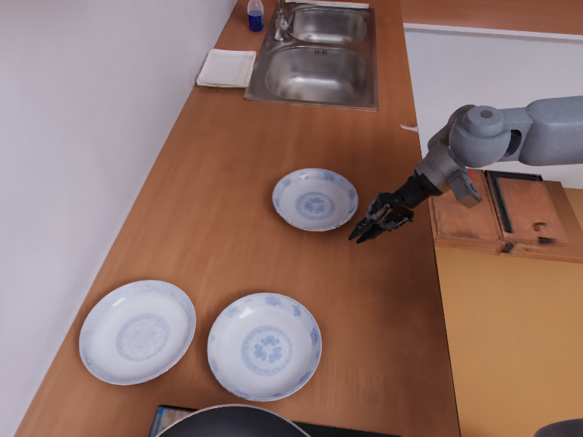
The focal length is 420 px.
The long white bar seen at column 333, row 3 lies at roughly 178.0 centimeters from the camera.
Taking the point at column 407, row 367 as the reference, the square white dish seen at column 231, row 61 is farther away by 69.2 centimeters.
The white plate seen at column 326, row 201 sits 101.2 centimeters from the camera.
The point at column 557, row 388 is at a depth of 159.1 centimeters.
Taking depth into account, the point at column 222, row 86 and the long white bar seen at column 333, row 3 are 79.0 centimeters apart.
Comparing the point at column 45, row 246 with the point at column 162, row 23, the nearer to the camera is the point at column 45, row 246.
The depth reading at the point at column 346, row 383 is 73.0 centimeters.
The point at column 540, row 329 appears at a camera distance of 175.1 centimeters.
